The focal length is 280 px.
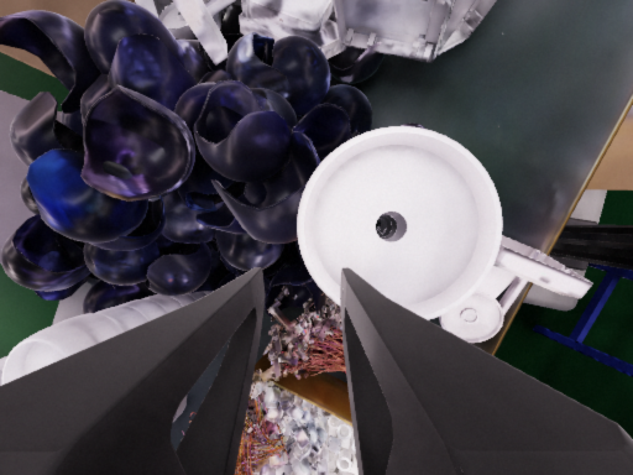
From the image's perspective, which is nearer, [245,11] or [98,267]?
[98,267]

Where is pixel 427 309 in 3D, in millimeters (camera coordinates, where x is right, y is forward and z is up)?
(54, 134, -35)

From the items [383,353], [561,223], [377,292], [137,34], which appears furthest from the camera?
[561,223]

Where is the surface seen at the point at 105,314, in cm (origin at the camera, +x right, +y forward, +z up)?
(-24.9, 32.6, -9.1)

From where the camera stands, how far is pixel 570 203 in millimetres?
429

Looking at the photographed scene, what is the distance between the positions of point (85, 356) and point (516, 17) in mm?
634

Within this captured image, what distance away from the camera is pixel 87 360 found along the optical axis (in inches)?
1.54

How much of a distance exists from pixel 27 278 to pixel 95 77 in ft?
0.878

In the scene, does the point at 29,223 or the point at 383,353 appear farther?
the point at 29,223

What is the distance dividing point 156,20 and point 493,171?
51.9 centimetres

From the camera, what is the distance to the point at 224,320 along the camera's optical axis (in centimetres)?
6.2

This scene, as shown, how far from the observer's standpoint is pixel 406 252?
14.6cm

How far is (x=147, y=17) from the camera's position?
1.064 ft

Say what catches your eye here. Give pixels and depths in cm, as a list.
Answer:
- dark dome cover [127,131]: 30.6 cm
- white cup [443,257]: 14.3 cm

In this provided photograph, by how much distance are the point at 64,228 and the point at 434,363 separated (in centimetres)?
36.1

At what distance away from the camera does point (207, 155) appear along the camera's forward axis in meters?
0.267

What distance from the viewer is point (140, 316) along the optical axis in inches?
13.63

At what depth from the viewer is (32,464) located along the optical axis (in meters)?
0.024
